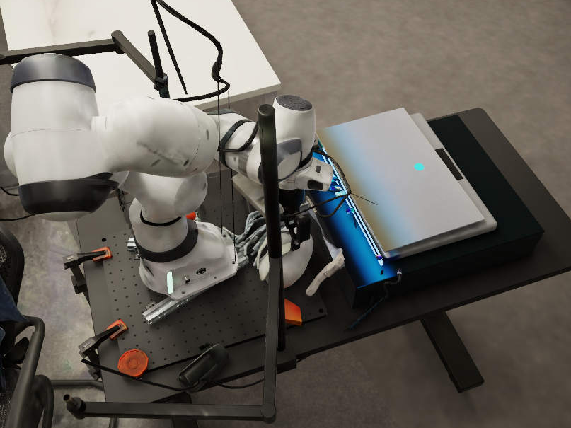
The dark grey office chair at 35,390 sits one hundred forty-six centimetres from the camera.
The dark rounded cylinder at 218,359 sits one hundred twenty-five centimetres from the camera.
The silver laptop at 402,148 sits one hundred forty-nine centimetres from the camera.
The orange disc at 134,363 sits one hundred twenty-six centimetres from the camera.
